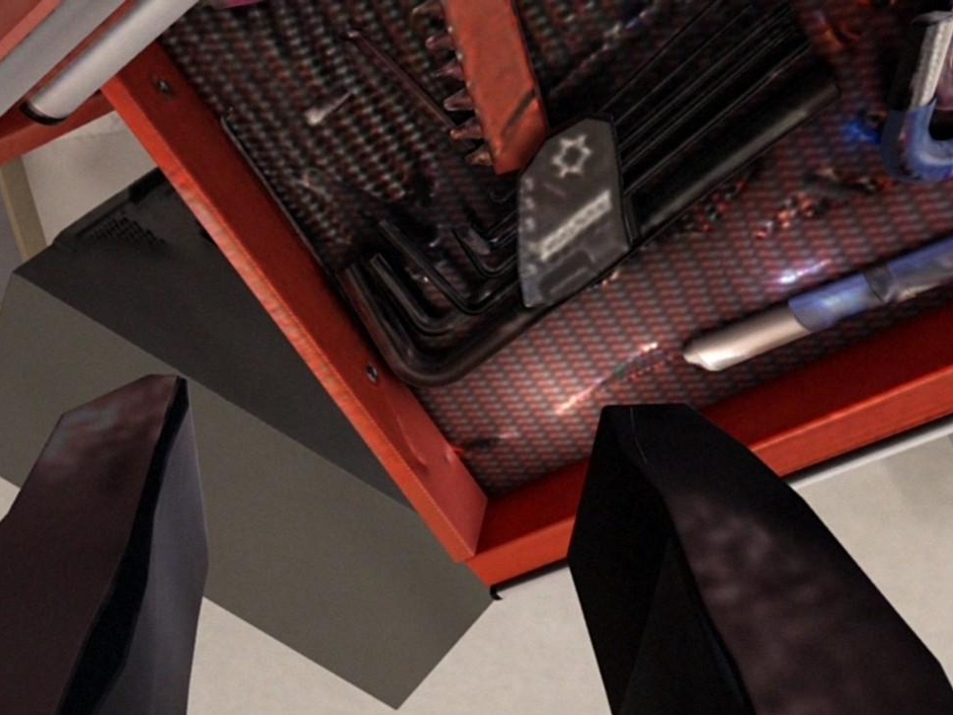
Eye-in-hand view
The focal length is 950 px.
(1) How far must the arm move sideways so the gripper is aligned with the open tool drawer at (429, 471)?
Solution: 18 mm to the right to line up with the open tool drawer at (429, 471).
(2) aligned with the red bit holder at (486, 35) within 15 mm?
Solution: no
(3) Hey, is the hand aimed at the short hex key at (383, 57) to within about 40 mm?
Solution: yes
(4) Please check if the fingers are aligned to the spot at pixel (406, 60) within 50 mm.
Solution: yes
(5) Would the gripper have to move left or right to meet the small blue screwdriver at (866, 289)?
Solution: The small blue screwdriver at (866, 289)? right.
